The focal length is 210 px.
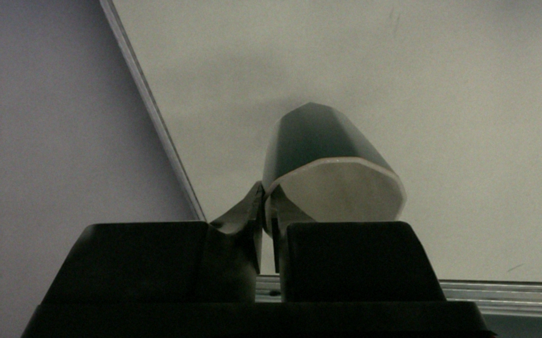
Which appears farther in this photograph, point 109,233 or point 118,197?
point 118,197

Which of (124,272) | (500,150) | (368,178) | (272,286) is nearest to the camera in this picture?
(124,272)

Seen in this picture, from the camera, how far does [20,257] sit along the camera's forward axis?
0.618ft

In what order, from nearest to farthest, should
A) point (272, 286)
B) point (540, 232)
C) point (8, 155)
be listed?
point (8, 155) < point (540, 232) < point (272, 286)

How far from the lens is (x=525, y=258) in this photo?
336mm

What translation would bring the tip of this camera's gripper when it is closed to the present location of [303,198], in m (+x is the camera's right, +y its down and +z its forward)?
(0.032, 0.019, 0.046)

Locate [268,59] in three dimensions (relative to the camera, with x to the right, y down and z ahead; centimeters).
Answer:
(-0.3, -12.9, 24.7)

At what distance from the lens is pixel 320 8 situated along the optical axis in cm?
21.7

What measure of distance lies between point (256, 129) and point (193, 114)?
91 mm

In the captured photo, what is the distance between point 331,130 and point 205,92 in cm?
21.0

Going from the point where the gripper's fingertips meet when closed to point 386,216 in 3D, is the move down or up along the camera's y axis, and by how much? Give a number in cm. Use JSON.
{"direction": "down", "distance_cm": 2.4}

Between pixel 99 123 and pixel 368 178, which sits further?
pixel 99 123

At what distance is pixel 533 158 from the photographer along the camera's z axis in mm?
259

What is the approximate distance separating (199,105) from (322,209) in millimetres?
216

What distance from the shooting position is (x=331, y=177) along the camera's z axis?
0.200 metres

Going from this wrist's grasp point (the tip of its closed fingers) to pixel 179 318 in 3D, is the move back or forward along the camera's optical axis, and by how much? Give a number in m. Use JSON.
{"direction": "back", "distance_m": 0.117}

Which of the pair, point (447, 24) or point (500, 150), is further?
point (500, 150)

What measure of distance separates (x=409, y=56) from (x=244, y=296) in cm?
27.5

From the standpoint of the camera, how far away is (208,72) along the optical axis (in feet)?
0.867

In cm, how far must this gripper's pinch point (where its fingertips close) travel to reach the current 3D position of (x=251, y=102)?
16.4

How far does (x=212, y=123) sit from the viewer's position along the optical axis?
0.978 ft

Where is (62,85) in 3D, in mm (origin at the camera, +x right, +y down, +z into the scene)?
(-228, -91, 230)

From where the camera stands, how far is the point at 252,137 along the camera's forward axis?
0.300 m

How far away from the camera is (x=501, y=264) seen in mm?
349

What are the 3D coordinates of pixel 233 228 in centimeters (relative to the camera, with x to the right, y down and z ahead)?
(-1.2, 1.9, 6.7)

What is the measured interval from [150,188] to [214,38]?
0.245m

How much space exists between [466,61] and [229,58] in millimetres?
258
